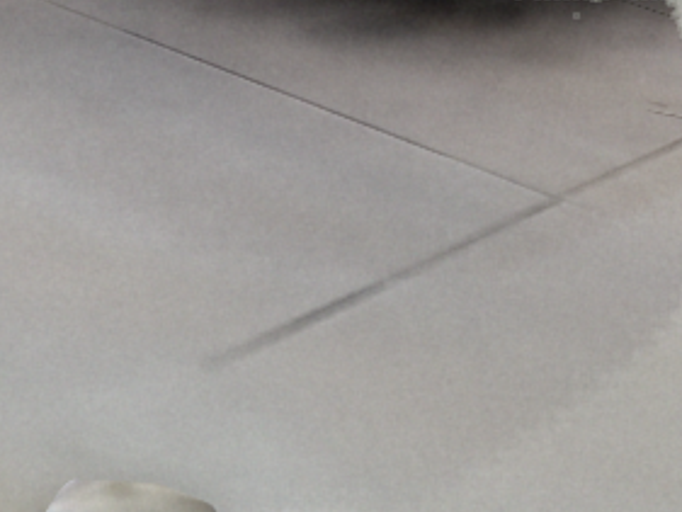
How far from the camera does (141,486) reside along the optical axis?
12.84 inches

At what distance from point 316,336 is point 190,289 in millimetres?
39

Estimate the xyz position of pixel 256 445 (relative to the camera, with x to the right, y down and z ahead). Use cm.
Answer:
(-2.0, 4.4, 36.5)

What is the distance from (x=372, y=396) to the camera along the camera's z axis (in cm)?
40.1

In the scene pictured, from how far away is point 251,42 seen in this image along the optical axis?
0.70m

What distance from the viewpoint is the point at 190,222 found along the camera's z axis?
1.591ft

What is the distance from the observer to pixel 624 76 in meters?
0.79

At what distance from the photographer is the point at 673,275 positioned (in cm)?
53.5

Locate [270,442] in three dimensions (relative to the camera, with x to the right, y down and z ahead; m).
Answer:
(-0.016, 0.044, 0.367)

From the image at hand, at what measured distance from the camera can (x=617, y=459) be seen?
399 mm

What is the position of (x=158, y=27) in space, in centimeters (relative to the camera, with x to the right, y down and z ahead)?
(-7.9, -9.9, 68.8)

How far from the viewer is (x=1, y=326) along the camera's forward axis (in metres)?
0.39

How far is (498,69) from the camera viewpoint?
2.458ft
